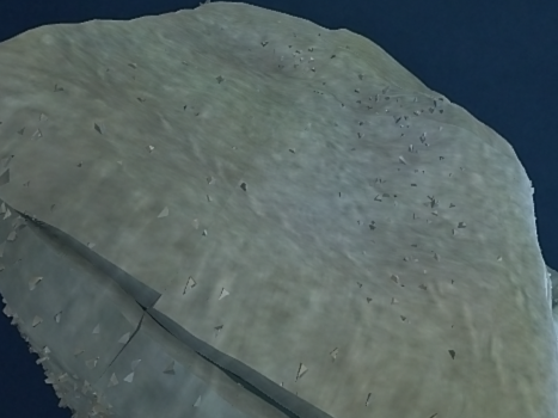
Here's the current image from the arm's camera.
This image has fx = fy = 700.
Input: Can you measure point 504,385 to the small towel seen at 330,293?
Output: About 2.5cm
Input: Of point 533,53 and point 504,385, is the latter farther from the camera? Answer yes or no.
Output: No
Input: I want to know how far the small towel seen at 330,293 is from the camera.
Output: About 9.0cm
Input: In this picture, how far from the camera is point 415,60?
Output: About 23.6cm
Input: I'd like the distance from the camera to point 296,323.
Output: About 8.7cm
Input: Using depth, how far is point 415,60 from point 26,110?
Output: About 16.9cm
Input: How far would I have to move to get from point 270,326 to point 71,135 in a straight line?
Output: About 3.4cm
